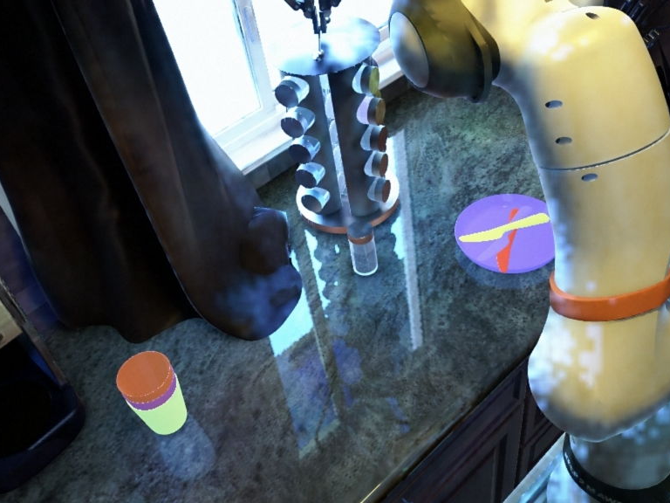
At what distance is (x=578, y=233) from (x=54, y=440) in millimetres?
820

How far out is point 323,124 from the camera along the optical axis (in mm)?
1172

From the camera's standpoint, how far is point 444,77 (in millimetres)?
586

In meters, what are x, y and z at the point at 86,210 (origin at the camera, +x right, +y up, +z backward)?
(-0.382, 0.064, -1.084)

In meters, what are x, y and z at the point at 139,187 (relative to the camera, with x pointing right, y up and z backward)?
(-0.277, 0.091, -0.999)

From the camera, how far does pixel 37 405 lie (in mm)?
1078

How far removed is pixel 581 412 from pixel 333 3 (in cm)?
72.4

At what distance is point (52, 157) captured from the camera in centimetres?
102.7

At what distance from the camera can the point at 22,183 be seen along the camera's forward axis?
1.008 meters

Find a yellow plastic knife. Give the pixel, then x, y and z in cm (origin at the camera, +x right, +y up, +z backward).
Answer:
[486,236], at (25.5, 2.6, -119.3)

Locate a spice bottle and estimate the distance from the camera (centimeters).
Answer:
[364,256], 118.0 centimeters

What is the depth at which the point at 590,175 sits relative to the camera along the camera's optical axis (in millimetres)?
557

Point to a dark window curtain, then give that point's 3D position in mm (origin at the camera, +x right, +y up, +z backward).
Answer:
(105,219), at (-353, 49, -1083)

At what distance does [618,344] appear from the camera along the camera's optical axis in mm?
580

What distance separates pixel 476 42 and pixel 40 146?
70.1cm

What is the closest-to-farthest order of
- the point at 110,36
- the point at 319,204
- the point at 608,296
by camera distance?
1. the point at 608,296
2. the point at 110,36
3. the point at 319,204

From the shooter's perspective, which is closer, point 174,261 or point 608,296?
point 608,296

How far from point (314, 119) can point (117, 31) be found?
1.139ft

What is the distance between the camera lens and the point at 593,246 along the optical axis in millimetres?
578

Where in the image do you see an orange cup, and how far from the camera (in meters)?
[143,376], 1.029 meters
